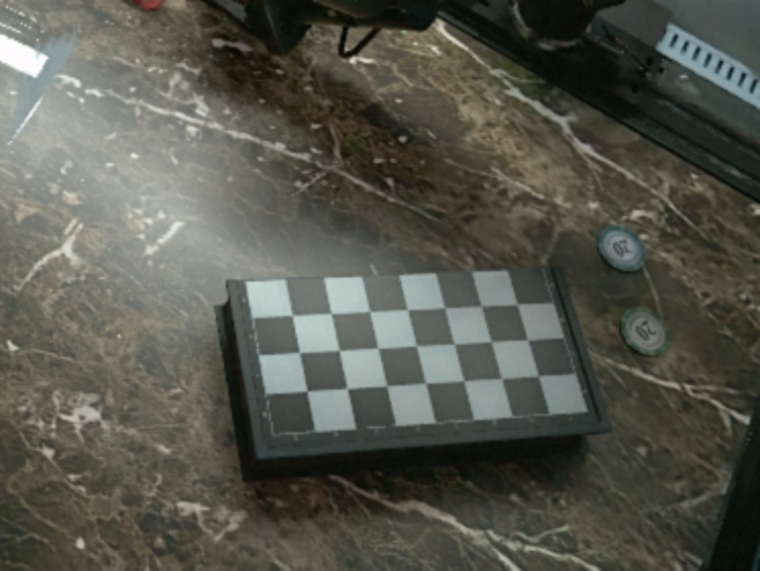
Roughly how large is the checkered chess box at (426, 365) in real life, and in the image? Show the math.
True span ≈ 25.0 cm
Edges: (226, 382), (588, 352)
Span in the image = √((588 - 226)² + (382 - 352)²) = 363 px
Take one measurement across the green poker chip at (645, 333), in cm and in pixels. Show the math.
True span ≈ 3.9 cm
Edges: (624, 312), (663, 351)
Span in the image = √((663 - 624)² + (351 - 312)²) = 55 px
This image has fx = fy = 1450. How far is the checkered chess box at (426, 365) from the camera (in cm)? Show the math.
Distance = focal length × true span / span in the image = 1450 × 25.0 / 363 = 99.9 cm
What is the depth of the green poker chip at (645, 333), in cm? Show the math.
Distance = focal length × true span / span in the image = 1450 × 3.9 / 55 = 102.8 cm
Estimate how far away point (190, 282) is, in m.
1.001
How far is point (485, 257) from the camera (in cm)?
107.3
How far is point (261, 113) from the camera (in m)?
1.103
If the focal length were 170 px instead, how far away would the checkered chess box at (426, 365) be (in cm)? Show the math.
Distance = focal length × true span / span in the image = 170 × 25.0 / 363 = 11.7 cm
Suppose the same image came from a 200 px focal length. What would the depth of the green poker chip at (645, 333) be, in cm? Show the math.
Distance = focal length × true span / span in the image = 200 × 3.9 / 55 = 14.2 cm
